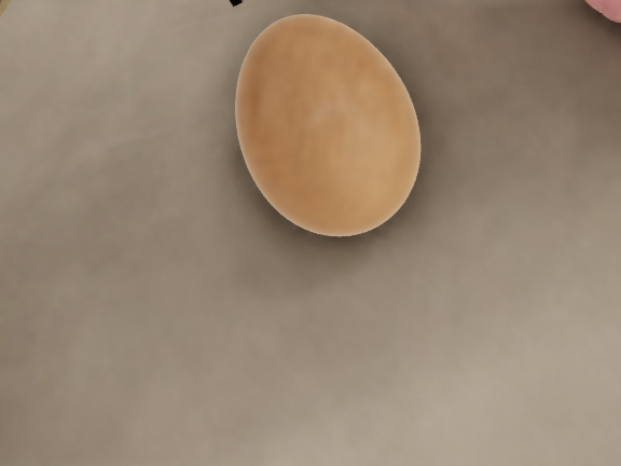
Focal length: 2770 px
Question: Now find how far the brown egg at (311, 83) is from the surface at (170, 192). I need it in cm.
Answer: 5.3 cm

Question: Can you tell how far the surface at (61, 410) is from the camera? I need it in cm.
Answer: 62.8 cm

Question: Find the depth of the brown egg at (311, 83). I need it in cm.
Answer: 60.1 cm

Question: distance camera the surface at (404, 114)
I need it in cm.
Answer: 60.8 cm

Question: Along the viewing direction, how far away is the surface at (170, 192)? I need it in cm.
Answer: 63.6 cm

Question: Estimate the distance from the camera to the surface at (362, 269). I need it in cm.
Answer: 63.3 cm

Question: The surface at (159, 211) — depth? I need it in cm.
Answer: 63.6 cm

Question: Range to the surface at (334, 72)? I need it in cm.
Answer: 60.2 cm

